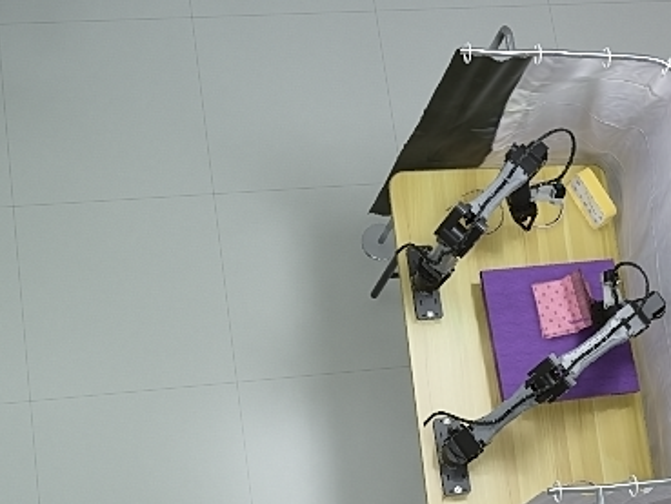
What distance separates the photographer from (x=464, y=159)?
421.8 cm

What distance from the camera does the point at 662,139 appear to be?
380.7 cm

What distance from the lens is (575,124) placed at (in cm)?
404.3

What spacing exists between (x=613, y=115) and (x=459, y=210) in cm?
51.1

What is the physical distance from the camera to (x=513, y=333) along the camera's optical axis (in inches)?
158.96

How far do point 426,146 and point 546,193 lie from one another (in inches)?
14.35

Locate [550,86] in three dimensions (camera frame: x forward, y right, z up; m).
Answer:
(3.805, 0.514, 0.396)

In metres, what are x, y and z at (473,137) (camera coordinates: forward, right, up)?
(4.050, 0.352, 0.291)

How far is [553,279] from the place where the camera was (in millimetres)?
4107

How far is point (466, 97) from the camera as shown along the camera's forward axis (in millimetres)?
3812

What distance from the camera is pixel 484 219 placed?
370.7 cm

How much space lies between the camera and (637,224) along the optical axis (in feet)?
13.244

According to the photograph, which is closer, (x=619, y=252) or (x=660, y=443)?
(x=660, y=443)

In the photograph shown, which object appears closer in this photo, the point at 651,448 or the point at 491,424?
the point at 491,424

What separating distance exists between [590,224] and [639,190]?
295 mm

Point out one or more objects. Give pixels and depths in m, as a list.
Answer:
- short trousers [557, 297]: 4.072 m
- yellow alarm clock [586, 201]: 4.258 m

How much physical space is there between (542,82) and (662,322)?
655 mm
